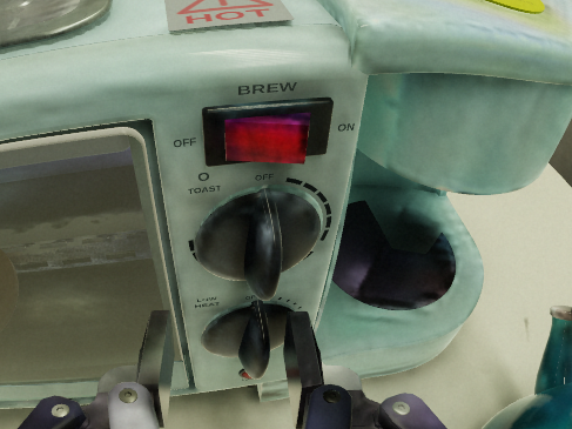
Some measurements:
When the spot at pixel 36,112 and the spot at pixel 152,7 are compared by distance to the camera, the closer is the spot at pixel 36,112.
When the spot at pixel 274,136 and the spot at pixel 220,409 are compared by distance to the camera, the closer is the spot at pixel 274,136.
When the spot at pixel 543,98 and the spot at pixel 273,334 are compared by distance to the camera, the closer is the spot at pixel 543,98.
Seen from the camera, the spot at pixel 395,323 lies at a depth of 23.8 cm.
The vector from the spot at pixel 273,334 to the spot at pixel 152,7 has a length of 12.4 cm.
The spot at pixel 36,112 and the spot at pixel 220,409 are 19.8 cm apart.
